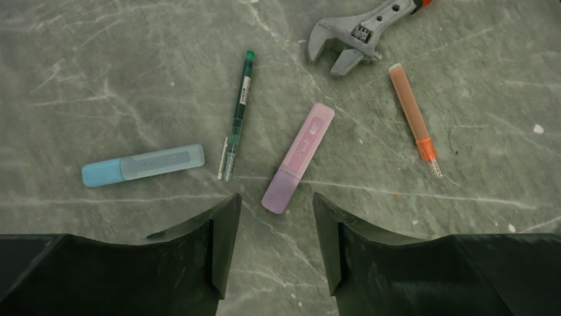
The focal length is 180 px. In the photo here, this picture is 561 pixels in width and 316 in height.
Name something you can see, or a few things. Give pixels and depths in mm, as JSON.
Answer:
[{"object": "adjustable wrench", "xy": [334, 35], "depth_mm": 185}, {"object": "pink highlighter pen", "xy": [302, 156], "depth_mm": 179}, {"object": "purple highlighter cap", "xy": [281, 194], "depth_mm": 175}, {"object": "orange marker pen", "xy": [413, 113], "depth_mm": 183}, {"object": "blue highlighter pen", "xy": [194, 159], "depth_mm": 186}, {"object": "blue highlighter cap", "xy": [97, 175], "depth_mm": 182}]

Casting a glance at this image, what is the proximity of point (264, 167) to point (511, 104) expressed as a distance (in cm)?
27.0

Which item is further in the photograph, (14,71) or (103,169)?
(14,71)

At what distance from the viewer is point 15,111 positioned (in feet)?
0.691

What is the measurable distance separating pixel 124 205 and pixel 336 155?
0.779 ft

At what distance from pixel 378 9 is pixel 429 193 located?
7.85 inches

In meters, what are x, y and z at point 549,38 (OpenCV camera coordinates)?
(0.289, -0.128, 0.195)

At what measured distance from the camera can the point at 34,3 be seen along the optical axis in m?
0.219

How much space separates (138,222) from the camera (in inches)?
7.77

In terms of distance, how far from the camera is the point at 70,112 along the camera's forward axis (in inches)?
8.20

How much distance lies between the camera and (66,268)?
0.108 feet

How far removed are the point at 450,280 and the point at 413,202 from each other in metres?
0.193

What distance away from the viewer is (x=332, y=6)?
8.10 inches

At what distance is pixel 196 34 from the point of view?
0.686 feet

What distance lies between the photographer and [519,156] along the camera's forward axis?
0.189 meters

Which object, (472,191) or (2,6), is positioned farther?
(2,6)

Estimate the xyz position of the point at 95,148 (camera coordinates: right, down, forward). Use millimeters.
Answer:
(-208, -10, 204)
